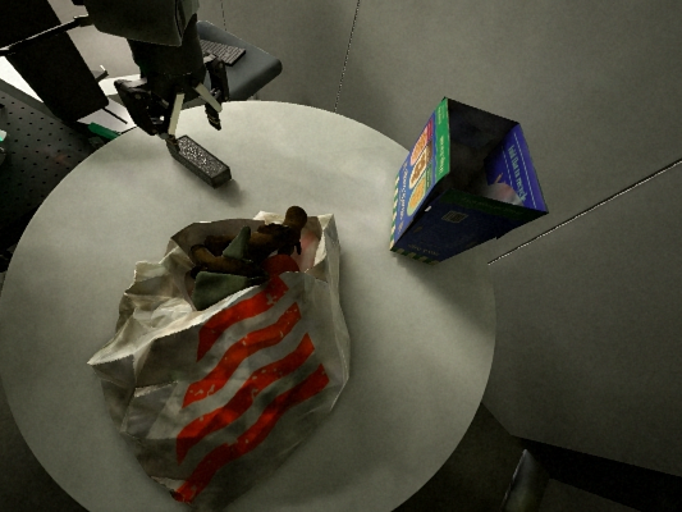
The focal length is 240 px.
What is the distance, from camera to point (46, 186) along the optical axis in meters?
0.509

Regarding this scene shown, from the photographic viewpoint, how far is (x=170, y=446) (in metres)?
0.293

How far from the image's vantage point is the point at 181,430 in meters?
0.292

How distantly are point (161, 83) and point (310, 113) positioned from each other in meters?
0.455

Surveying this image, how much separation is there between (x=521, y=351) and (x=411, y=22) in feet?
4.423

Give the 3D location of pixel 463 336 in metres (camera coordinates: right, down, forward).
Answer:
(0.256, 0.167, 0.495)

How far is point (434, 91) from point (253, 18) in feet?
3.647

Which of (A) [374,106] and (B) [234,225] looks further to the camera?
(A) [374,106]

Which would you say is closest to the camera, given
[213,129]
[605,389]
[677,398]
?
[213,129]

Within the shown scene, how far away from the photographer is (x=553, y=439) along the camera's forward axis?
121.9 centimetres

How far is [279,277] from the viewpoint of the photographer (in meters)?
0.328

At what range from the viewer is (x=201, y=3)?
152.0cm

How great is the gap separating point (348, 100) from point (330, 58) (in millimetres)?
175

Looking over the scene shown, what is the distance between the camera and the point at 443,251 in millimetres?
500

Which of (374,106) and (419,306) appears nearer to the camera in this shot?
(419,306)

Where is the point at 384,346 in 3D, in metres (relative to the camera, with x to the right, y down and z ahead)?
(0.082, 0.169, 0.447)

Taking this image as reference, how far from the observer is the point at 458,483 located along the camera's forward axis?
4.270 feet
